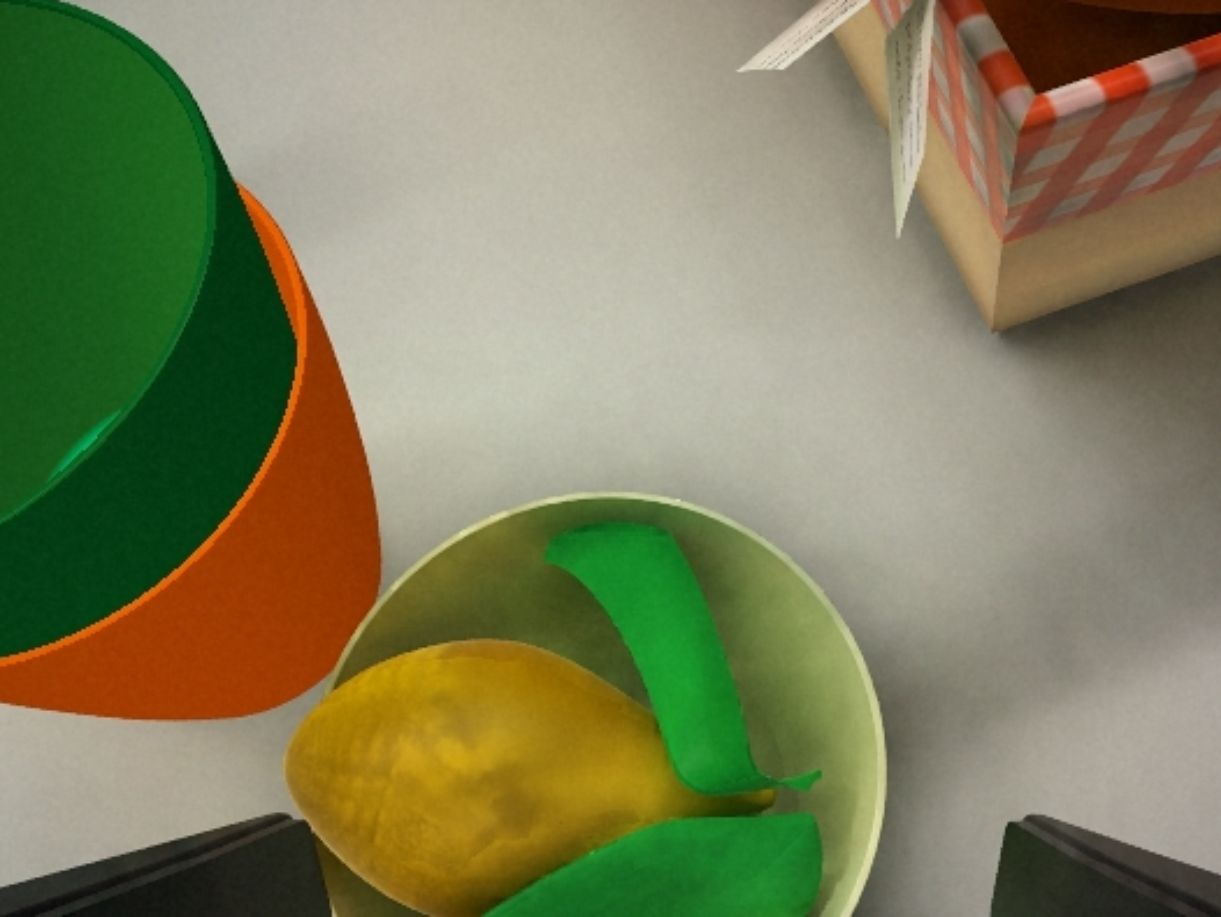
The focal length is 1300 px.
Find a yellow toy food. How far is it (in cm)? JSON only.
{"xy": [514, 746], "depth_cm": 16.4}
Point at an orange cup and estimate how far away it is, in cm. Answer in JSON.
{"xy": [184, 658], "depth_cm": 17.0}
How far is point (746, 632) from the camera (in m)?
0.211
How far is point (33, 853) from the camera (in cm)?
22.0
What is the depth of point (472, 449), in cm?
24.6
